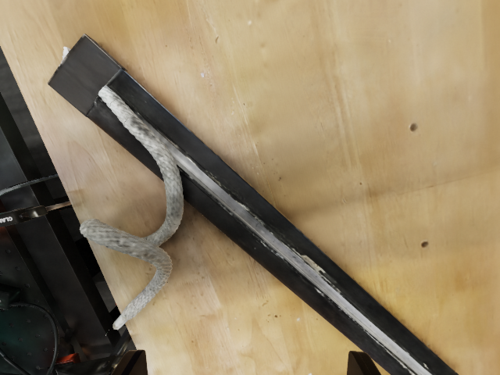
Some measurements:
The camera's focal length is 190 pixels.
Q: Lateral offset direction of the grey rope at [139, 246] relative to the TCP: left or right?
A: Left.
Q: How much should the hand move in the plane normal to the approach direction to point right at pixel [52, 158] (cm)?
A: 25 centimetres left, 9 centimetres up.
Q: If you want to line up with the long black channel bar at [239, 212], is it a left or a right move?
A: Left.
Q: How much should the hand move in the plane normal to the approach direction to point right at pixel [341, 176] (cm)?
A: 12 centimetres right, 7 centimetres up.
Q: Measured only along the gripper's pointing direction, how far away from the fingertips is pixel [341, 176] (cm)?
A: 16 centimetres.
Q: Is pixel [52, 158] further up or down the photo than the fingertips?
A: Up.
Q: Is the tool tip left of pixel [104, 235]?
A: No.
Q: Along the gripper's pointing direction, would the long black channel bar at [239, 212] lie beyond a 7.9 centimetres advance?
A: Yes.
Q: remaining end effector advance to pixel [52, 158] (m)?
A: 0.16 metres.
